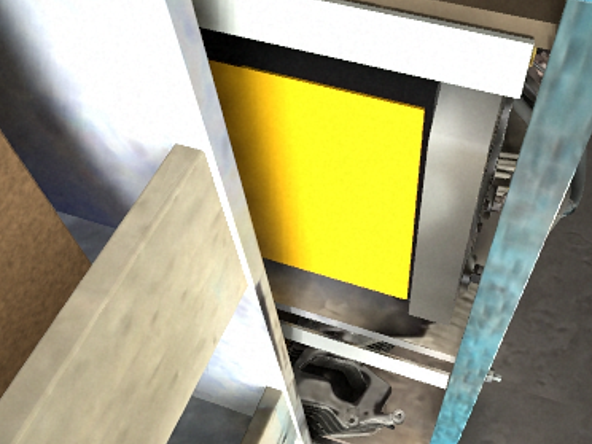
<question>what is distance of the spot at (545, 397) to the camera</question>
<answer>105.5 centimeters</answer>
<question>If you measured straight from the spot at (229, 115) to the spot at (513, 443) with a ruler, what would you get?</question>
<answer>83.9 centimeters</answer>
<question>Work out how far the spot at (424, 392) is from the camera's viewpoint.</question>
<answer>83.5 centimeters</answer>
